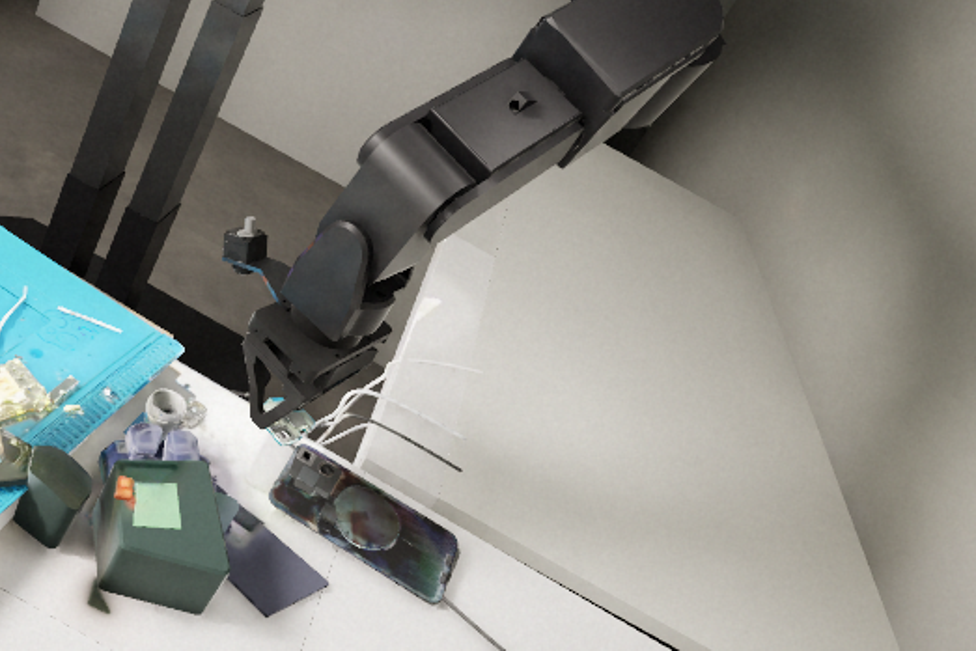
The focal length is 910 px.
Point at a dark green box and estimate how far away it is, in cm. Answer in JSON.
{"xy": [142, 506], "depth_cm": 59.5}
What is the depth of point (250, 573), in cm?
65.5
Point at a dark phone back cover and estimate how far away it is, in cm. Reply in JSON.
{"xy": [398, 554], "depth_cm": 72.7}
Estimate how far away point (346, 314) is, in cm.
61.1
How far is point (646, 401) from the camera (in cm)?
110.9
